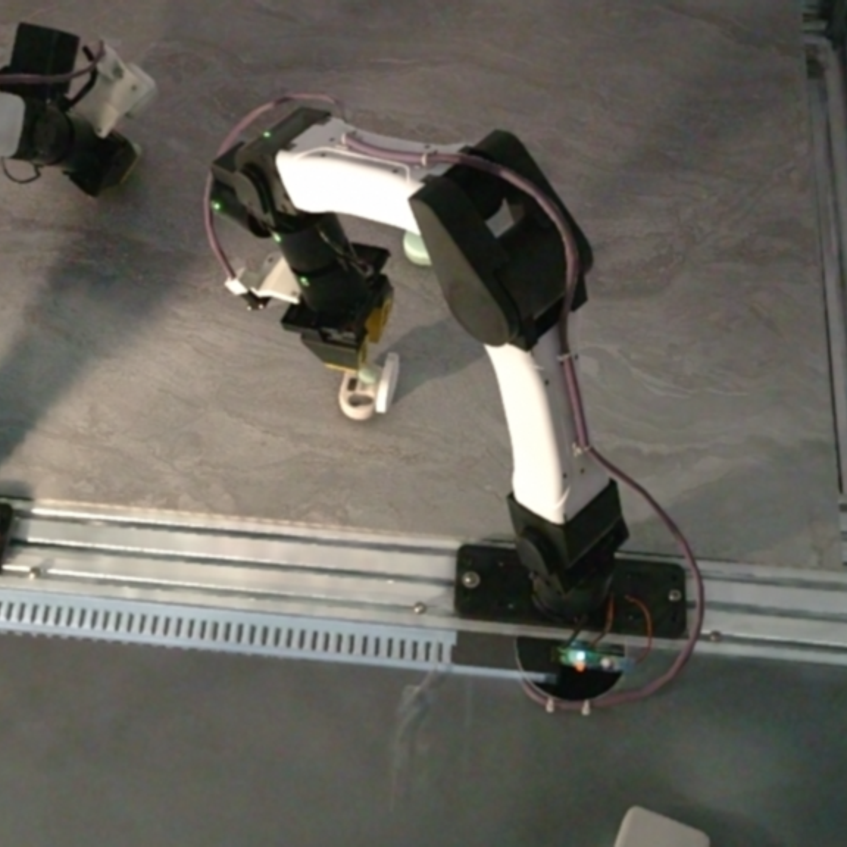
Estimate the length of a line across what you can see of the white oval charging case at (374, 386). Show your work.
Actual span ≈ 6.1 cm
Opposite edges: (339, 401), (396, 378)
Span in pixels = sqrt((396 - 339)^2 + (401 - 378)^2) = 61 px
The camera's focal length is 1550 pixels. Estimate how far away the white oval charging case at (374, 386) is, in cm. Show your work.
Depth = focal length * actual span / span in pixels = 1550 * 6.1 / 61 = 155.0 cm
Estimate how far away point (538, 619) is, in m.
1.350
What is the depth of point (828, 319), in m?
1.568
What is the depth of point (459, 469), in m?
1.445
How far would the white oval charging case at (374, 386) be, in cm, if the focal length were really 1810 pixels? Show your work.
Depth = focal length * actual span / span in pixels = 1810 * 6.1 / 61 = 181.0 cm
